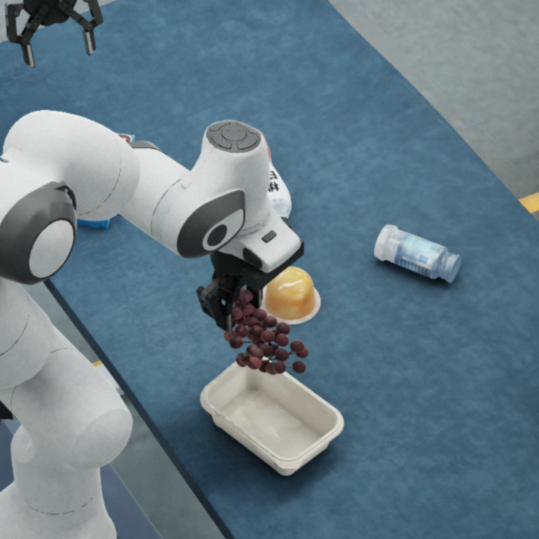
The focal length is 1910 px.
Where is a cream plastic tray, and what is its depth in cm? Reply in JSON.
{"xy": [250, 399], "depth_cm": 270.9}
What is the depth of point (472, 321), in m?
2.801
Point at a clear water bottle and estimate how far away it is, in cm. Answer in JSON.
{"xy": [411, 248], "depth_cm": 283.7}
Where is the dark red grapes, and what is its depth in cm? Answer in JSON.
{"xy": [254, 322], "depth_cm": 261.7}
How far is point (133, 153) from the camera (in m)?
2.172
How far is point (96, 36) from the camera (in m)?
3.260
